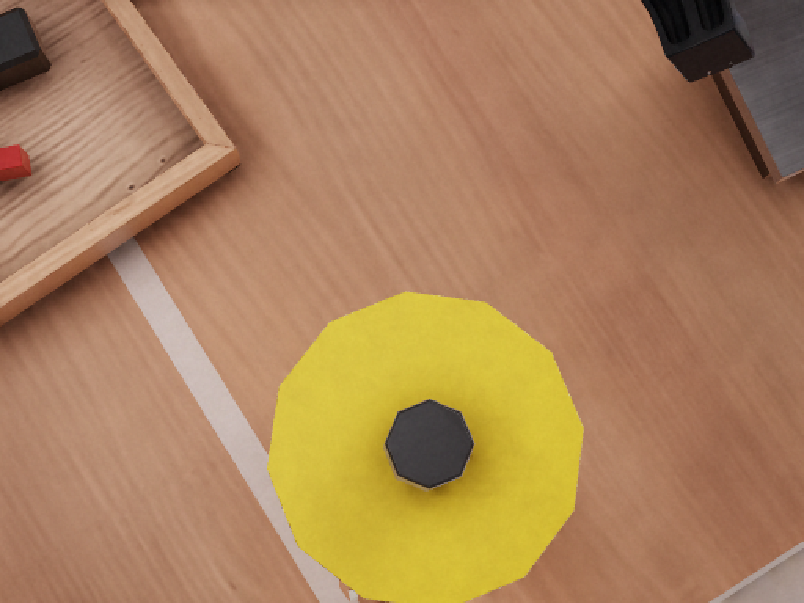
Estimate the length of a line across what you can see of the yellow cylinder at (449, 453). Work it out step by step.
Actual size ~ 7.8 cm
Edge pixels: (273, 430), (579, 470)
Size in pixels = sqrt((579 - 273)**2 + (470 - 430)**2) = 309 px
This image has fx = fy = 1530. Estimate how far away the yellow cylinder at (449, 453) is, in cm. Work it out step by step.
Distance = focal length * actual size / size in pixels = 1530 * 7.8 / 309 = 38.6 cm
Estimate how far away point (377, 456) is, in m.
0.385
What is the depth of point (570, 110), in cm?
58.0
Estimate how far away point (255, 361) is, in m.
0.563
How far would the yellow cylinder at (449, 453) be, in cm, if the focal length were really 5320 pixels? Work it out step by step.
Distance = focal length * actual size / size in pixels = 5320 * 7.8 / 309 = 134.3 cm
